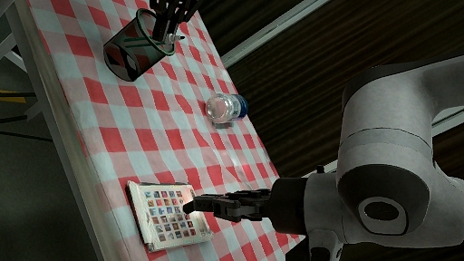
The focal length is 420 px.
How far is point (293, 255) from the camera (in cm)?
51.4
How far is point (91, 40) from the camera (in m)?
0.686
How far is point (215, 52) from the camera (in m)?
1.151
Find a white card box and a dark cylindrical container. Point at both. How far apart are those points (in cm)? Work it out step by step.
White card box: pixel (151, 218), depth ≈ 59.0 cm
Dark cylindrical container: pixel (138, 51), depth ≈ 67.3 cm
Difference in the image plane ≈ 25.5 cm
Depth difference = 67.3 − 59.0 = 8.3 cm
Total distance = √(difference in the image plane² + depth difference²) = √(25.5² + 8.3²) = 26.8 cm
